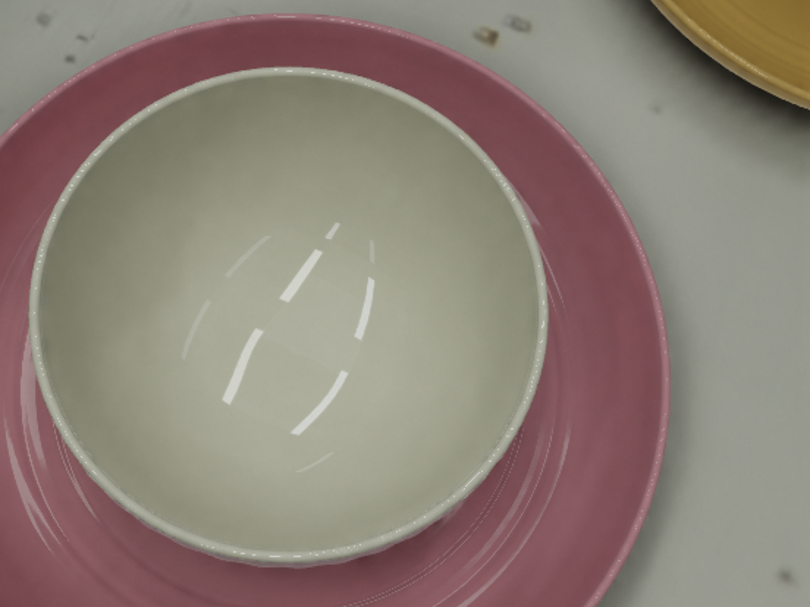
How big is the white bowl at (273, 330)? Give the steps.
True span ~ 11.9 cm
Opposite edges: (108, 495), (467, 136)
Apparent span = sqrt((467 - 108)**2 + (495 - 136)**2) = 508 px
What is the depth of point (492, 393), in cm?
28.7
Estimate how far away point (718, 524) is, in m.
0.320
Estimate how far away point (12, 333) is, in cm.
32.1
